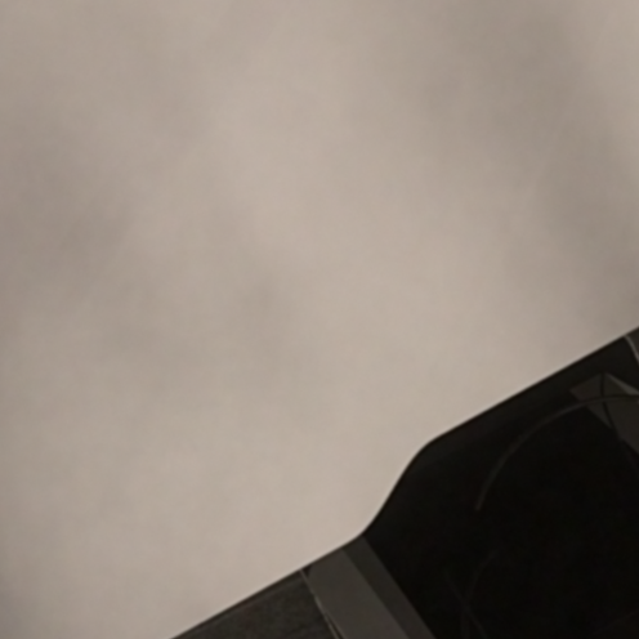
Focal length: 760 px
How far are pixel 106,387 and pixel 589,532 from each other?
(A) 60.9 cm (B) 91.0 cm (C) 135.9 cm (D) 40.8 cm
A
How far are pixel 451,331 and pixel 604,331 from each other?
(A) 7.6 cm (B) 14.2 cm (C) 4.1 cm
A
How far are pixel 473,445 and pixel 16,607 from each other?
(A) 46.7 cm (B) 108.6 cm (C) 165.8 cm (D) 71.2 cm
D
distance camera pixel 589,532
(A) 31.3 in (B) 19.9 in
A
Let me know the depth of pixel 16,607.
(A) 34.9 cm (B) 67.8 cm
A
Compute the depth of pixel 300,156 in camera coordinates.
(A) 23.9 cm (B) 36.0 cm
B
